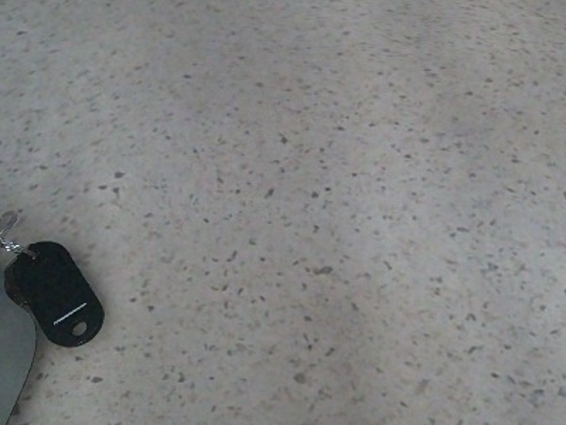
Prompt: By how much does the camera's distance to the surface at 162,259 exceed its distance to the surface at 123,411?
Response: approximately 34 mm

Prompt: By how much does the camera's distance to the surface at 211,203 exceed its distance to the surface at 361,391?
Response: approximately 57 mm

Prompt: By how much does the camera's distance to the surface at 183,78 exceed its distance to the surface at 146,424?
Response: approximately 102 mm

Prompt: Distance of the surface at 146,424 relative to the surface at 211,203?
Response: approximately 94 mm

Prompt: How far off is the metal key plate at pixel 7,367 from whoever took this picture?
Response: approximately 185 mm

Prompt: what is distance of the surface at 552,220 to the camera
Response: approximately 196 mm

